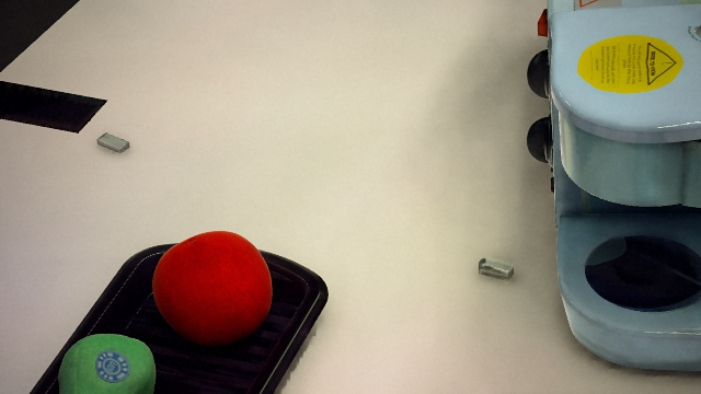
(1) Planning a pinch grasp on the red plush toy at pixel column 197, row 291: how wide is it? Roughly is fine.
Solution: 8 centimetres
(2) Guess how far the red plush toy at pixel column 197, row 291 is from the lens. Roughly is fine.
Solution: 140 centimetres
